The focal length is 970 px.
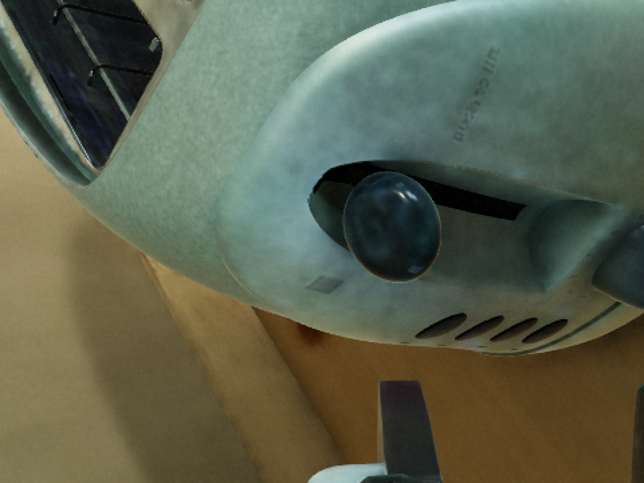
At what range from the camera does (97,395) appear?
0.38m

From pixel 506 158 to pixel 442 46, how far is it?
3.2 centimetres

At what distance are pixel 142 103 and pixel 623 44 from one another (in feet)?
0.36

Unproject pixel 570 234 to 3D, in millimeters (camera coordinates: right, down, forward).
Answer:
(64, -2, 248)

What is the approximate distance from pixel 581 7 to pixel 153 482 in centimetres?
24.3

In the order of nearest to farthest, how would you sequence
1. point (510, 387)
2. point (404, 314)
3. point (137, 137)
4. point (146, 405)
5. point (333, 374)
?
point (137, 137) < point (404, 314) < point (510, 387) < point (146, 405) < point (333, 374)

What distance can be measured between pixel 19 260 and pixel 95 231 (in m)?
0.05

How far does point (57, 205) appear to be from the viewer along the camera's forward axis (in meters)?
0.46

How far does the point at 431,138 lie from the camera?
0.20m

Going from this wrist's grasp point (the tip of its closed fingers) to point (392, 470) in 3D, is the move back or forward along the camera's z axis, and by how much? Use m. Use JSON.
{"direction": "back", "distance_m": 0.035}

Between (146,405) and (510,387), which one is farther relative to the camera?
(146,405)

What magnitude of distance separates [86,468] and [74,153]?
0.15 m

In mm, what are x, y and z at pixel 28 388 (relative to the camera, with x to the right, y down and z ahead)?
(-111, 55, 371)

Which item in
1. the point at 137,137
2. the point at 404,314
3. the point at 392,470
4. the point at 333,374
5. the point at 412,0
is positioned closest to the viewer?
the point at 392,470

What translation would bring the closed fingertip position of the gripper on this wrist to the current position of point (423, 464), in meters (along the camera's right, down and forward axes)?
(-0.022, -0.003, -0.034)

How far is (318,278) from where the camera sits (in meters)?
0.22

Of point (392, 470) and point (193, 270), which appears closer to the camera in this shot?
point (392, 470)

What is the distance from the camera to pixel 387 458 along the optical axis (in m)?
0.14

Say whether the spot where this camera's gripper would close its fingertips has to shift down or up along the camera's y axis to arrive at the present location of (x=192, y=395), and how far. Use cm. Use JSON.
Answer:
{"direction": "down", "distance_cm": 3.0}

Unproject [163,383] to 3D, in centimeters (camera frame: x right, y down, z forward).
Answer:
(-6.6, 5.8, 40.5)

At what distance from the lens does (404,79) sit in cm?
19.1

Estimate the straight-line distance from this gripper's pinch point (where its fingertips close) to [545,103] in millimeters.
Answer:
74

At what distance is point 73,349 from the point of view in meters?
0.40

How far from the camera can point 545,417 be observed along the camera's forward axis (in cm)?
35.1

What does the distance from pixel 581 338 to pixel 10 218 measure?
25.8 cm

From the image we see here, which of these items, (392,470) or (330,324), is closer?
(392,470)

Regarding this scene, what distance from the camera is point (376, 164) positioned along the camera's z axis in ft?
0.70
